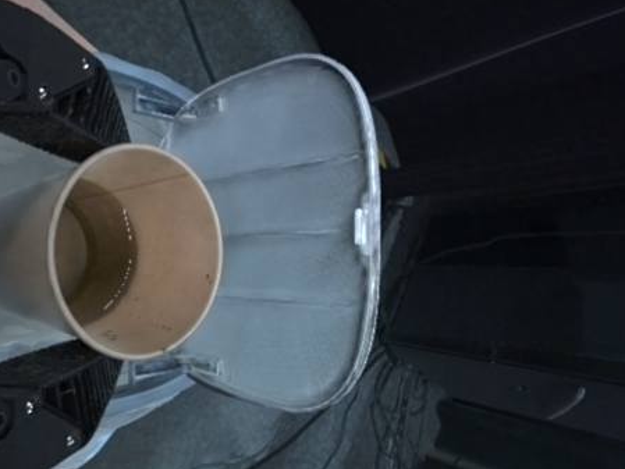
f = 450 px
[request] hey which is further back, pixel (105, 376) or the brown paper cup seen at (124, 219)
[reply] I think the brown paper cup seen at (124, 219).
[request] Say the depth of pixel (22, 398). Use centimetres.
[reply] I'd say 11.1 cm.
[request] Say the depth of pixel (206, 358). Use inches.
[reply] About 9.9 in.
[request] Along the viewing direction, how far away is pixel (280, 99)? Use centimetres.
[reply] Approximately 22.6 cm.
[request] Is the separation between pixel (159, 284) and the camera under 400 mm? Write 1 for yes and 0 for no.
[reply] 1
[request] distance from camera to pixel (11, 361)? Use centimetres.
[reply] Its depth is about 14.0 cm.
